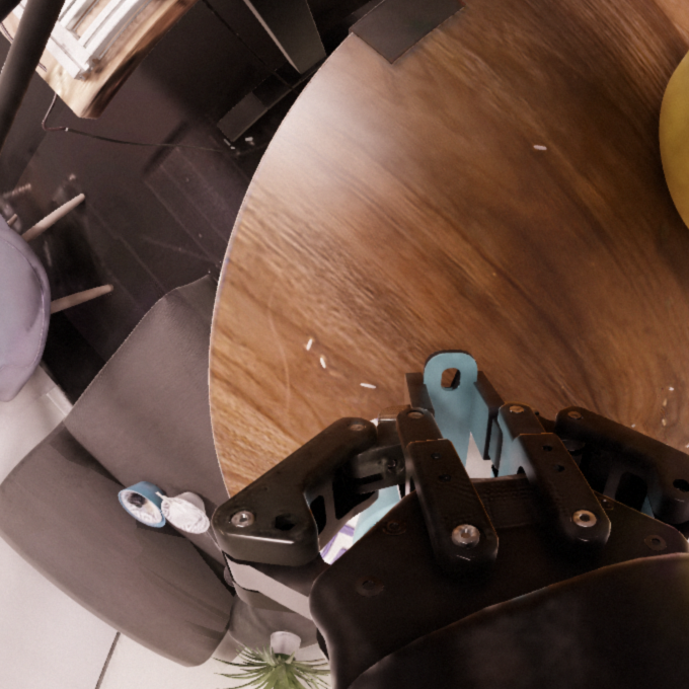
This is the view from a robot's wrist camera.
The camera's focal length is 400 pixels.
### I'm trying to figure out if point column 70, row 178 or the chair at column 16, row 313 is closer to the camera. Which?
The chair at column 16, row 313

### Pick the nearer of point column 263, row 339 and the yellow bowl at column 682, row 109.
The yellow bowl at column 682, row 109

### Which of these two is further from the camera: point column 651, row 466, point column 371, row 287?
Point column 371, row 287

### Can you estimate how far the yellow bowl at column 682, row 109 is from the chair at column 16, row 313, in cm?
134.6 cm

### What's the distance to point column 349, row 540 from the camera position, in cm?
24.2 cm

### depth check: point column 63, row 383 vs point column 591, row 272, which is farther
Point column 63, row 383

